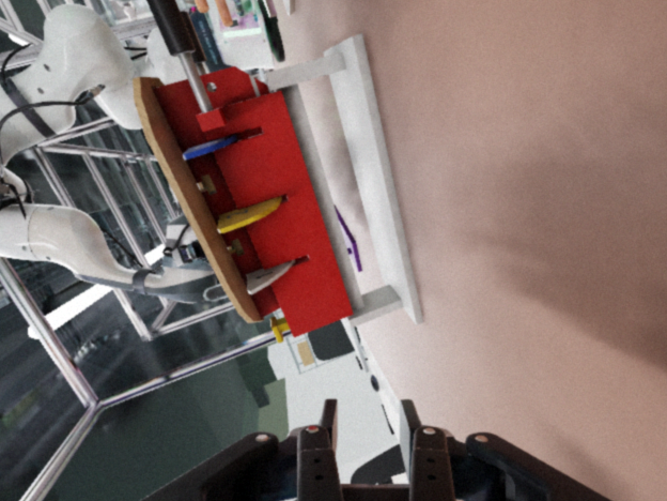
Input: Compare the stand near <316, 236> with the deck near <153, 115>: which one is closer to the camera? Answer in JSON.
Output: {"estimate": "deck"}
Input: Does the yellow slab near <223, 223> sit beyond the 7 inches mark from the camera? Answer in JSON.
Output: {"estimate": true}
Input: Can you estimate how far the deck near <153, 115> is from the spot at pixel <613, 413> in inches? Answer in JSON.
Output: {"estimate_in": 15.8}
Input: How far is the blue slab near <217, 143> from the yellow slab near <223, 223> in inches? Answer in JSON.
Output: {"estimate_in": 3.1}
